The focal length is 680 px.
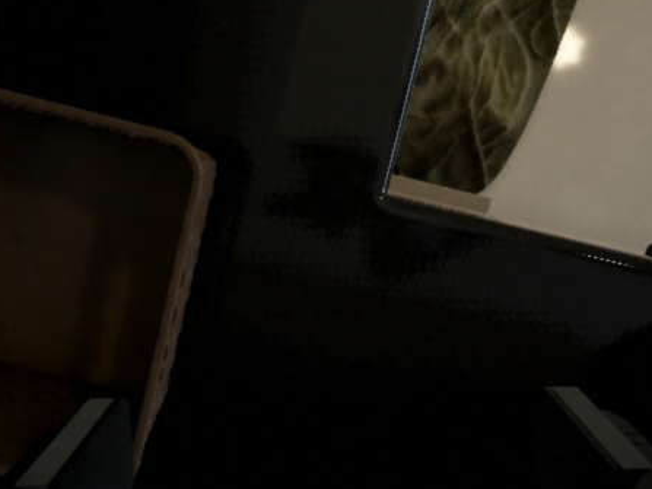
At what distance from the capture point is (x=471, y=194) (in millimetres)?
1222

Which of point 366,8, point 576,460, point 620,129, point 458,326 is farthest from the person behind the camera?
point 620,129

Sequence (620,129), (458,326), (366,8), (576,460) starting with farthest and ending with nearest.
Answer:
(620,129), (458,326), (366,8), (576,460)

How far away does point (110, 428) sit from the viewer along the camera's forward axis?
130mm

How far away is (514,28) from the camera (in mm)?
1220

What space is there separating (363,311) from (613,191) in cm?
100.2

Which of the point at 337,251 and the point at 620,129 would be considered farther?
the point at 620,129

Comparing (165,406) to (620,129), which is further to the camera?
(620,129)

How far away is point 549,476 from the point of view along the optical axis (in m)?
0.136

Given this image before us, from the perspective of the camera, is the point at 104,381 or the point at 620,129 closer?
the point at 104,381

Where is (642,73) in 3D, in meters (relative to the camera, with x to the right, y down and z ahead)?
(0.587, -0.316, 1.241)

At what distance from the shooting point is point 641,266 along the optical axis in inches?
16.66

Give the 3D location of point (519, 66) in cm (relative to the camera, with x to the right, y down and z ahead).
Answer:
(35.4, -32.4, 122.6)

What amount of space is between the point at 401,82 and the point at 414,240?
9.6 cm

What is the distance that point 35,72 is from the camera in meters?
0.408

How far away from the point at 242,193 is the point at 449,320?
0.152 m

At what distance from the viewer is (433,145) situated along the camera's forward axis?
4.128ft

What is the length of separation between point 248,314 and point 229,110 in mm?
127

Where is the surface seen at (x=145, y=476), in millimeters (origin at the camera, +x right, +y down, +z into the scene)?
(-117, 150, 443)

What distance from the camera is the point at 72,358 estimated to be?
431 millimetres

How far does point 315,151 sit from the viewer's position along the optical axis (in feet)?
1.358

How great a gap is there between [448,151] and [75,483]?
1188mm

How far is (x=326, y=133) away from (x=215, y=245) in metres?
0.097
